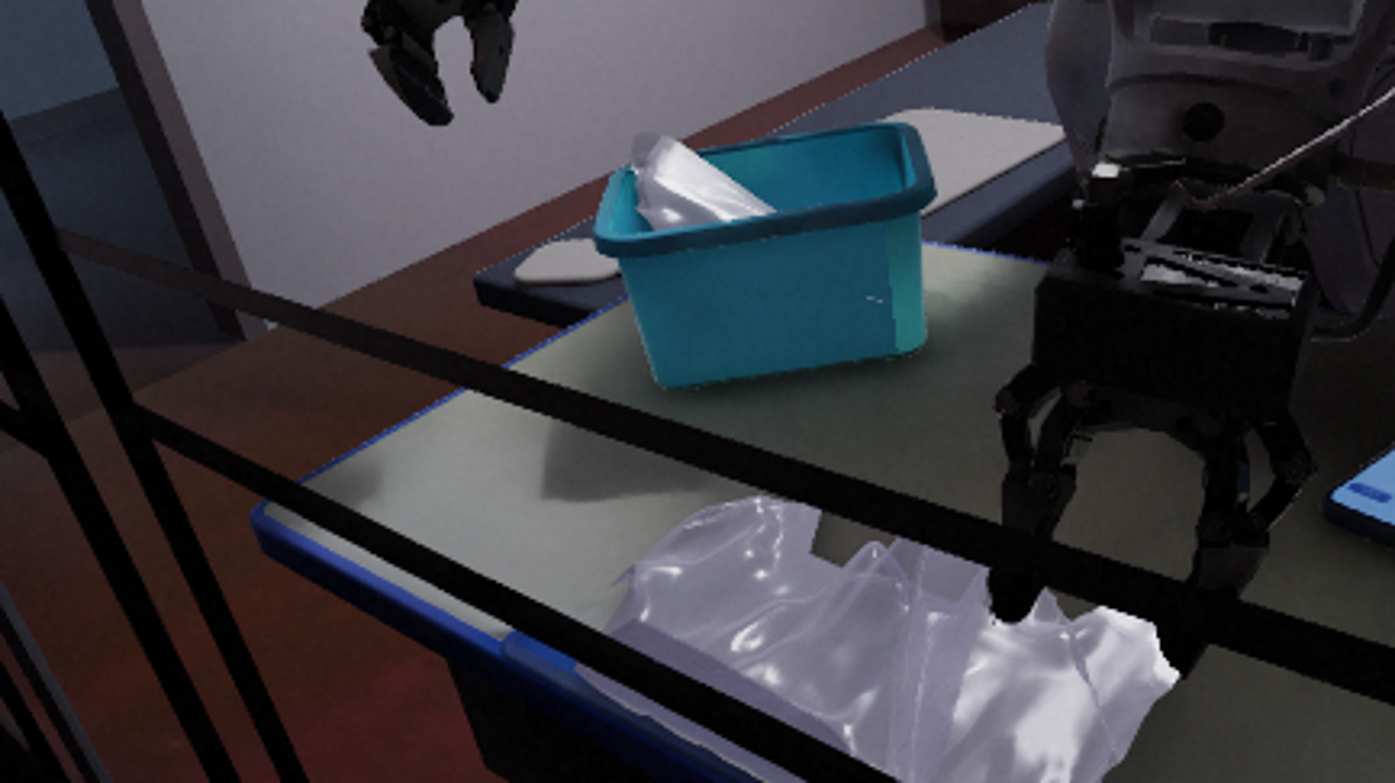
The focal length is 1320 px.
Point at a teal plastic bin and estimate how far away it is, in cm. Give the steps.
Pixel: (720, 330)
Opposite edges: (625, 280), (920, 234)
Size in the image = √((920 − 625)² + (280 − 234)²) = 299 px
True size ≈ 16.6 cm
Depth = focal length × true size / size in the image = 1320 × 16.6 / 299 = 73.3 cm
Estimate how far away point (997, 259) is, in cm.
86.8
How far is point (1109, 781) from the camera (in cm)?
46.4
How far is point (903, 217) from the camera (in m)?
0.720
